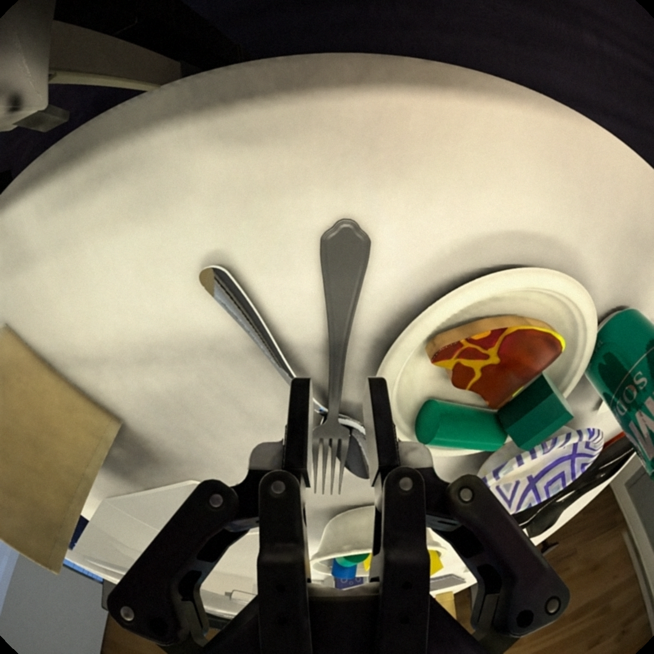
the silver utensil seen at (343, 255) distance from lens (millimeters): 134
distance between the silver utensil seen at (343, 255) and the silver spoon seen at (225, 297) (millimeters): 59
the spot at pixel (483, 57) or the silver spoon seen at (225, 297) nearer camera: silver spoon seen at (225, 297)
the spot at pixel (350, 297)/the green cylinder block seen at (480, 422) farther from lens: green cylinder block seen at (480, 422)
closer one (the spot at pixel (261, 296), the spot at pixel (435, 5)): spot at pixel (261, 296)
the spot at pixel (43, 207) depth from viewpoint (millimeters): 113
